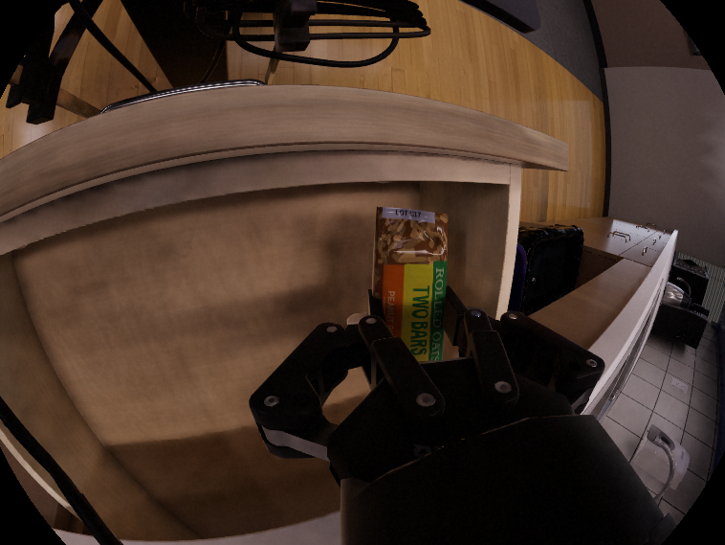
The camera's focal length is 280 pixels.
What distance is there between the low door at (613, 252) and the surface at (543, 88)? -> That's roughly 118.3 centimeters.
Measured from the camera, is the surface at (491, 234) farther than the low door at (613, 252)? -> no
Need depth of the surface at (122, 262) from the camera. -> The depth is 13.6 centimeters.
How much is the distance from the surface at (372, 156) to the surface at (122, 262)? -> I get 17.1 centimeters.
